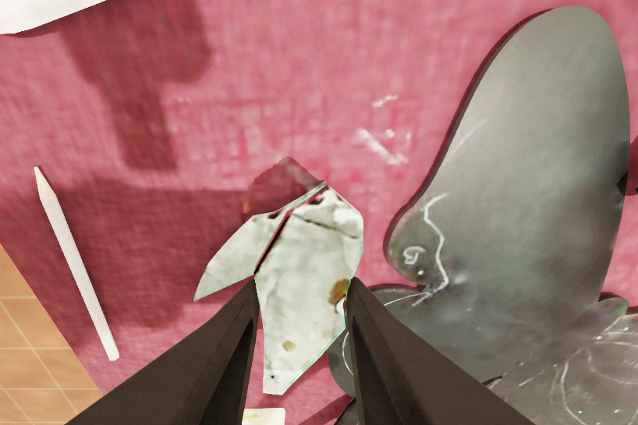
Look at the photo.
Along the gripper's pointing direction, how far is the fingertip plane from the paper strip at column 260, row 421 in centimeters? Round it.
around 2cm

If the hand keeps moving straight where it points, how far until the fingertips are level with the white pencil at column 58, row 222 in centimeters? Round it.
around 3cm

Side of the white pencil at column 58, row 222 with respect to the end effector: left or right?
left

Do we move right or left to line up with the paper strip at column 260, row 421?
left

